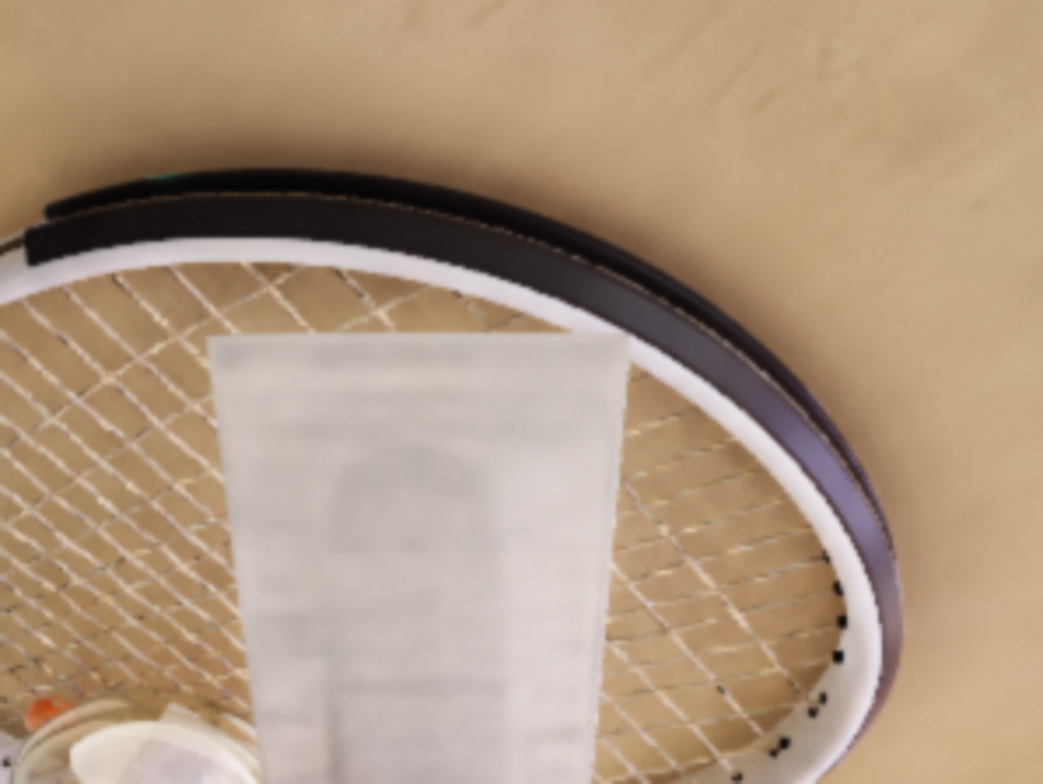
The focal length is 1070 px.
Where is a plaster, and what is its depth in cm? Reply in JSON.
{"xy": [362, 512], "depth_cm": 9.8}
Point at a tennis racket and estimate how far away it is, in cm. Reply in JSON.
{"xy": [82, 232], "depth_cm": 20.7}
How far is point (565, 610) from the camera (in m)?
0.103
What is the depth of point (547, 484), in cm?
9.6
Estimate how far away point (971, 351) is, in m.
0.207
